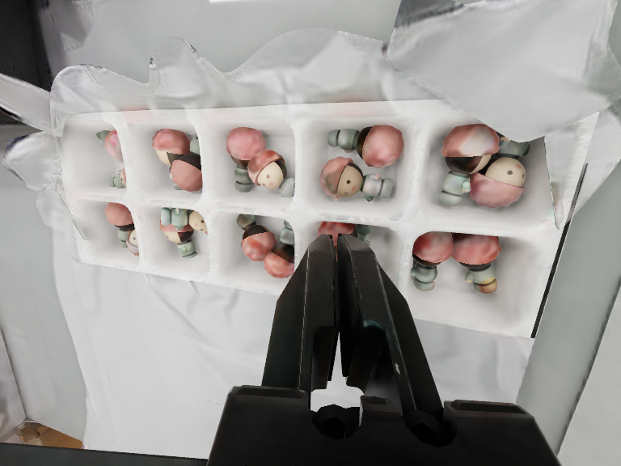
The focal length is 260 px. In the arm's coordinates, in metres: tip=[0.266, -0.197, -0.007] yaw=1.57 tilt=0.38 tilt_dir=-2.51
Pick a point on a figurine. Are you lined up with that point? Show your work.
Figurine: at (473, 152)
Spot straight below the gripper: (339, 234)
Error right in the image ≈ 0.047 m
Error up in the image ≈ 0.037 m
Image right, in the arm's axes = (cos(yaw), sin(yaw)) = (cos(1.57), sin(1.57)) = (0.001, 1.000)
Image up, in the arm's axes = (-sin(yaw), cos(yaw)) = (-1.000, 0.001)
Move = error right × image right + error up × image up = 0.047 × (0.001, 1.000) + 0.037 × (-1.000, 0.001) = (-0.037, 0.047) m
New position = tip + move = (0.266, -0.197) + (-0.037, 0.047) = (0.229, -0.150) m
Distance to move = √((-0.037)² + 0.047²) = 0.060 m
Lined up (within 0.02 m)? 0.060 ≥ 0.02, so no
